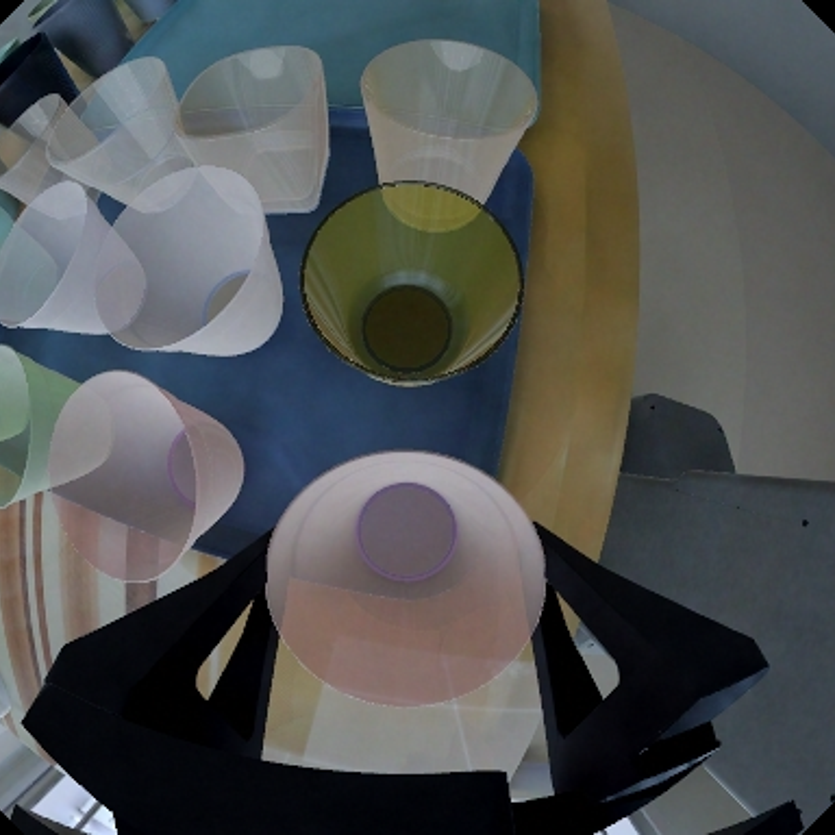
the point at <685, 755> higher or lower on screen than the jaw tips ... lower
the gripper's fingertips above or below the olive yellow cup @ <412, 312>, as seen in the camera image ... below
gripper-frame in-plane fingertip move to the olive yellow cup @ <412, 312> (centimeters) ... 0.4 to the right, 4.7 up
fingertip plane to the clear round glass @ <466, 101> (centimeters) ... 11.6
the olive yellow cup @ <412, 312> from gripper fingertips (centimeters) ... 11.4
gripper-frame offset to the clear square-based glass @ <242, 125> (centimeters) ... 9.2 to the left, 15.9 up, 13.6 forward
